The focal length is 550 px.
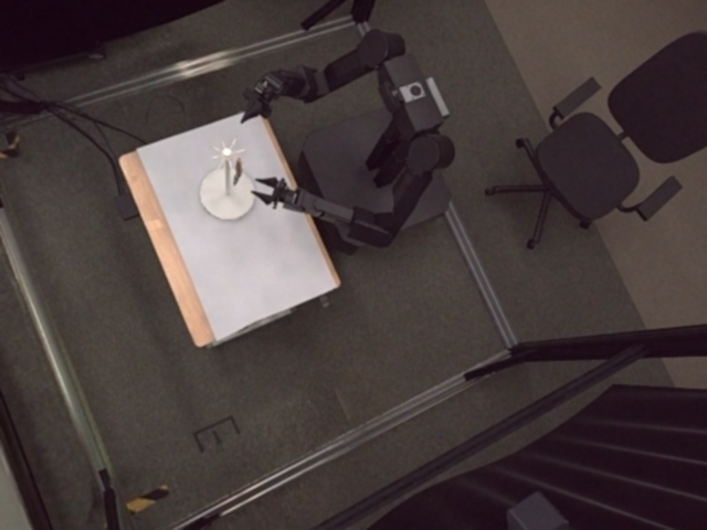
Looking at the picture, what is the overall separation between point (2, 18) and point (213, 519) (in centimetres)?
231.9

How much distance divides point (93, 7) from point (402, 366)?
2234mm

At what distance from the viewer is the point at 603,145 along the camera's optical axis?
8.914ft

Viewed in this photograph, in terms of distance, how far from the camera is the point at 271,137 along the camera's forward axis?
2272 mm

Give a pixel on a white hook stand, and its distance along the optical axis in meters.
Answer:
[220,202], 2.148 meters

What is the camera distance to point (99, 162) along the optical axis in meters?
2.683

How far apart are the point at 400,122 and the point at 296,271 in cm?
70.1

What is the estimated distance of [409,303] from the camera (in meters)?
2.868

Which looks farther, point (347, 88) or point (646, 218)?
point (347, 88)

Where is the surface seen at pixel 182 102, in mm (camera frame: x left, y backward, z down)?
(870, -2823, -831)

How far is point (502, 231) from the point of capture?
10.017 ft

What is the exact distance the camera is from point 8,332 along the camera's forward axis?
2465mm

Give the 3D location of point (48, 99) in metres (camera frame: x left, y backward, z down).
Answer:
(1.484, -2.689, -0.802)

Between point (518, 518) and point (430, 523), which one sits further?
point (430, 523)

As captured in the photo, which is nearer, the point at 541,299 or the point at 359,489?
the point at 359,489

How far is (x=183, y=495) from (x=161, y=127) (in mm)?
1760

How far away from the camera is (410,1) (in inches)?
126.30

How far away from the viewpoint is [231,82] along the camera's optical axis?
289.6 centimetres
